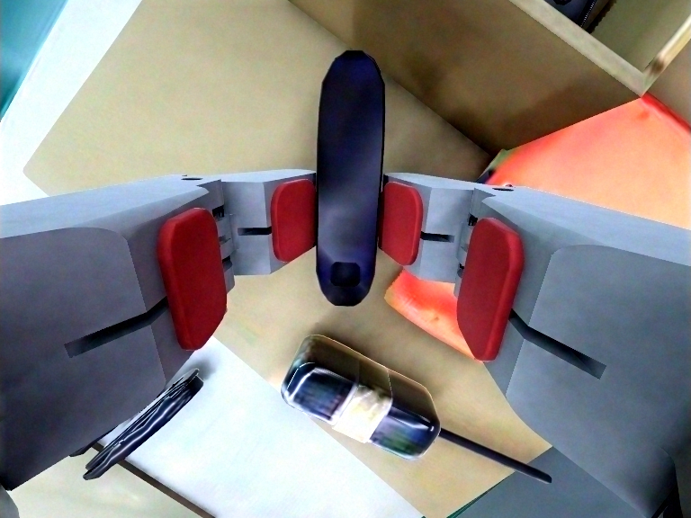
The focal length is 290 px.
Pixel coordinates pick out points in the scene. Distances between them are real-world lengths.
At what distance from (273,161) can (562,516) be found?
5.718 ft

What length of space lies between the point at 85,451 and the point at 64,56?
0.763 feet

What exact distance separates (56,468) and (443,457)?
28.2cm

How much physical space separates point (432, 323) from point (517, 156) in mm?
98

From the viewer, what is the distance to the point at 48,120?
0.165 m

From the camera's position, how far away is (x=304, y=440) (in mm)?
207

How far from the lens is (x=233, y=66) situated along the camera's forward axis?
15.4 centimetres

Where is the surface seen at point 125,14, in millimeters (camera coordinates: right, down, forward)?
(-117, -130, 153)

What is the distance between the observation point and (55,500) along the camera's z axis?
0.217m

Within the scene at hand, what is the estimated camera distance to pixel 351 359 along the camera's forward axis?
0.171m

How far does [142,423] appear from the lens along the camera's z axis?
0.176m

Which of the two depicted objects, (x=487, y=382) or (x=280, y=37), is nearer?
(x=280, y=37)

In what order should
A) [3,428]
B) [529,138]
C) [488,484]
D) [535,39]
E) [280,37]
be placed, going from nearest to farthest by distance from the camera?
[3,428] < [535,39] < [529,138] < [280,37] < [488,484]

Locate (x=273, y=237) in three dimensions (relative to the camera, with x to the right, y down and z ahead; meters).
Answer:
(-0.026, -0.008, 0.105)

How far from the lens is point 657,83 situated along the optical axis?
5.97 inches

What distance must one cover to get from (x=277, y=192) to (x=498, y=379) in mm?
84

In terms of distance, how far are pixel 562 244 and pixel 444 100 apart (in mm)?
121

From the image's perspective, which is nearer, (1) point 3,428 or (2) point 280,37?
(1) point 3,428

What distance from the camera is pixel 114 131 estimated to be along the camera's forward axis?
0.163 meters

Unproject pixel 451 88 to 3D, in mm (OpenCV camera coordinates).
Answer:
(47, -76, 128)

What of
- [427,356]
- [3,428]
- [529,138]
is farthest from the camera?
[427,356]

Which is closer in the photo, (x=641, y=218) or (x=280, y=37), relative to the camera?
(x=641, y=218)

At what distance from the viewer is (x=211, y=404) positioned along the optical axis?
7.97 inches
